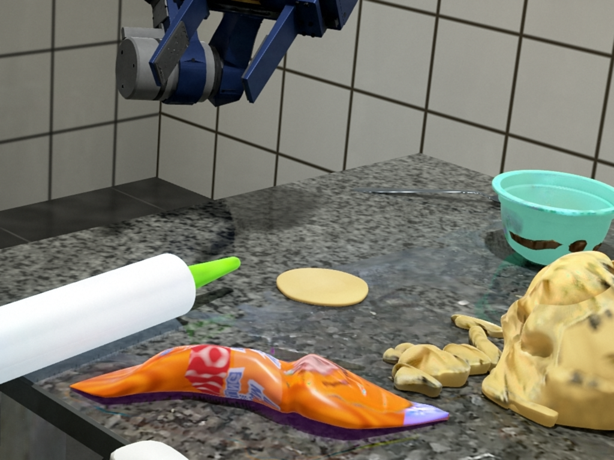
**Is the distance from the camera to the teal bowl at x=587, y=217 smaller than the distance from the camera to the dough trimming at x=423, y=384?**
no

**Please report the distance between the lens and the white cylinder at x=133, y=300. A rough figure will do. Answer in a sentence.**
The distance from the camera to the white cylinder at x=133, y=300 comes out to 92 centimeters.

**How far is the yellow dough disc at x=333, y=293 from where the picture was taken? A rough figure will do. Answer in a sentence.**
From the lens, the yellow dough disc at x=333, y=293 is about 105 centimeters away.

